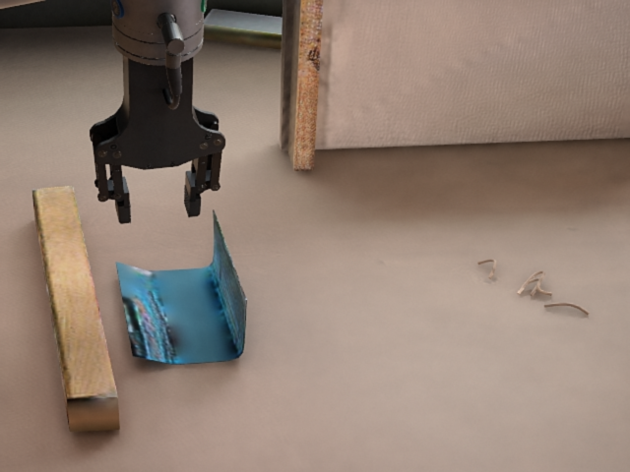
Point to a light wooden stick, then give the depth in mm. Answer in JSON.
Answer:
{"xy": [77, 338], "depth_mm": 788}

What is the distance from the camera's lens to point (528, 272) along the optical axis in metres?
0.93

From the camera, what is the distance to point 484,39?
104.3cm

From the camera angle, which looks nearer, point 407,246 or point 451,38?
point 407,246

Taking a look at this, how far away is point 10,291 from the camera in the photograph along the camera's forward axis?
2.875 feet

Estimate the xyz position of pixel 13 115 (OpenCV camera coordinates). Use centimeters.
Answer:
(-28.8, -11.5, 110.7)

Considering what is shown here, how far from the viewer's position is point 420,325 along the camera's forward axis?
866 mm

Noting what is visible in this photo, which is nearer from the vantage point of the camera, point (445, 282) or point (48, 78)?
point (445, 282)

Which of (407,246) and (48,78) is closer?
(407,246)

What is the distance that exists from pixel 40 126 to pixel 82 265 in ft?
0.91

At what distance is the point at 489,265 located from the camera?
3.070ft

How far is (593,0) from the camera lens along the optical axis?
103.9 cm

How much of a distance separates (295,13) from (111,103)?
0.24 metres

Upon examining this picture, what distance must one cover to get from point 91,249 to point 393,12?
13.15 inches

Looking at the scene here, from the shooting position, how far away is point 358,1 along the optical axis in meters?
1.00

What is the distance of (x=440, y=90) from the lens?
106.5 cm

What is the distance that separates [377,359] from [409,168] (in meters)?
0.28

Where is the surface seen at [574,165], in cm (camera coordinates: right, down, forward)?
(24.2, -6.6, 107.9)
